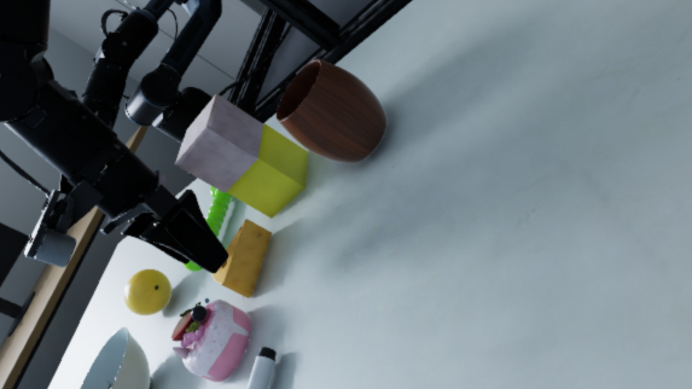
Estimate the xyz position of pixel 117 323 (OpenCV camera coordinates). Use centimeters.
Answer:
(-36.8, 20.7, 87.8)

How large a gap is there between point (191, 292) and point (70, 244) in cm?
26.0

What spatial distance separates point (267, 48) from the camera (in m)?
1.054

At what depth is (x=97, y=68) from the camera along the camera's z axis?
845 mm

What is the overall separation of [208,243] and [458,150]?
23.1 cm

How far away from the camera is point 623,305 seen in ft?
0.803

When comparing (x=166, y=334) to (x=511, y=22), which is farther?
(x=166, y=334)

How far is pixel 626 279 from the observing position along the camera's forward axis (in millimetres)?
249

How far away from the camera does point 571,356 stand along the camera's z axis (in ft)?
0.824

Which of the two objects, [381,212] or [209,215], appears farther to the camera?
[209,215]

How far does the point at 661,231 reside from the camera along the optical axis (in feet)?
0.813

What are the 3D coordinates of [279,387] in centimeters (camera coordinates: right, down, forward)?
(-5.0, 14.3, 41.7)

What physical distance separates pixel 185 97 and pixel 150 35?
12.4cm

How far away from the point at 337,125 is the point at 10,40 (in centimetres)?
27.2

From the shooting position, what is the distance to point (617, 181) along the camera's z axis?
0.909ft

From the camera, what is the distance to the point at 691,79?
27.3cm

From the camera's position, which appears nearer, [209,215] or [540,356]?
[540,356]
